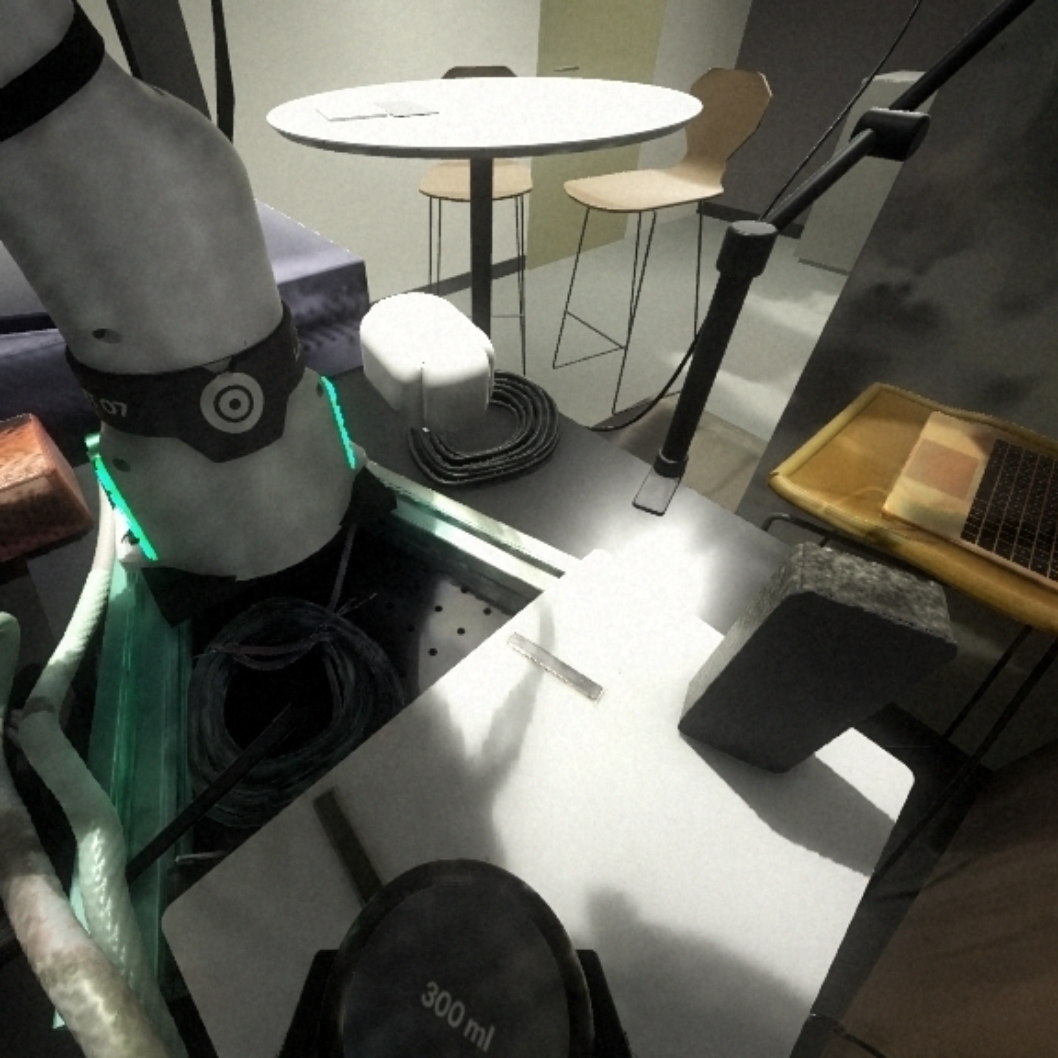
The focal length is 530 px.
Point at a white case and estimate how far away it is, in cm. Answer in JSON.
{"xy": [417, 375], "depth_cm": 47.0}
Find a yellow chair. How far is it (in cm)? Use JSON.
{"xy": [832, 482], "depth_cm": 78.5}
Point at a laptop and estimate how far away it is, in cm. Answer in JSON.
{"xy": [998, 489], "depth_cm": 74.7}
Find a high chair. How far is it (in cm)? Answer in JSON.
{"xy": [630, 208], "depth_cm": 167.4}
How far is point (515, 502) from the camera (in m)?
0.48
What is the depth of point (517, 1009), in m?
0.11
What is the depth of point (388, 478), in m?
0.42
